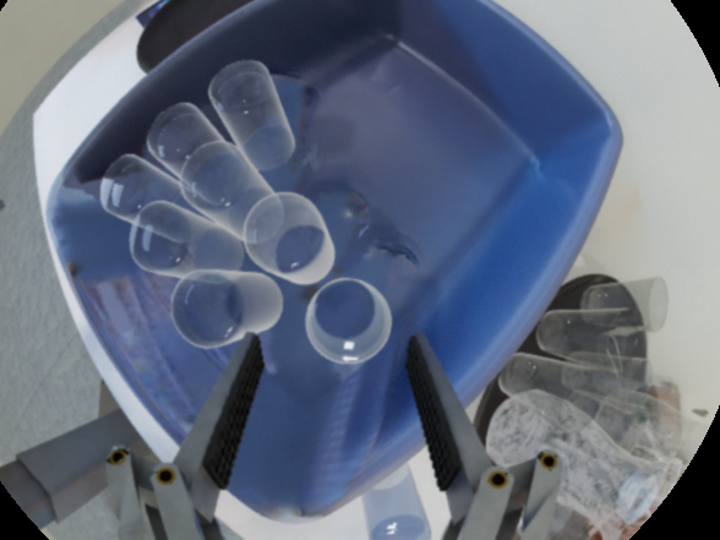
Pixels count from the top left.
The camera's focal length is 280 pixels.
> Relative to the gripper, how far over to the left or right is the tall glass seen at (550, 393) in centimeters? No need to be exact. Answer in JSON. Count right as positive.
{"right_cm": 19}
> How far does the arm still need to advance before the fingertips are even with the tall glass seen at (550, 393) in centimeters? No need to be exact. Answer in JSON.
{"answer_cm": 1}
> L/R offset to point (70, 236) from the tips in centimeters? No need to be exact. Answer in JSON. Positive means right.
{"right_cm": -24}
